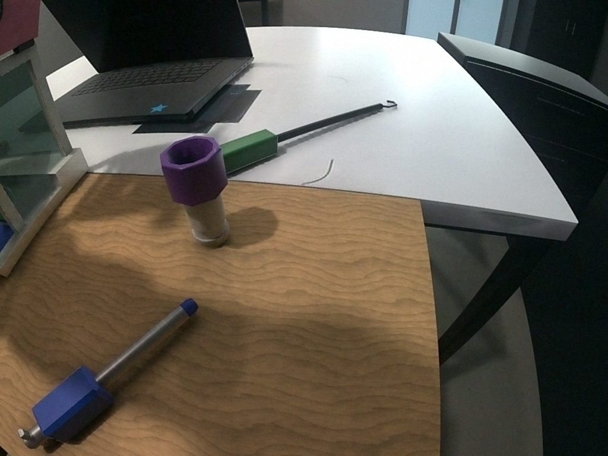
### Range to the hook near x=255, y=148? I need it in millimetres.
257 mm

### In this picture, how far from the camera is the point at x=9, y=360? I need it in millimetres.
129 mm

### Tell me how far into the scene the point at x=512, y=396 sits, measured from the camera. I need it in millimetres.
731 mm

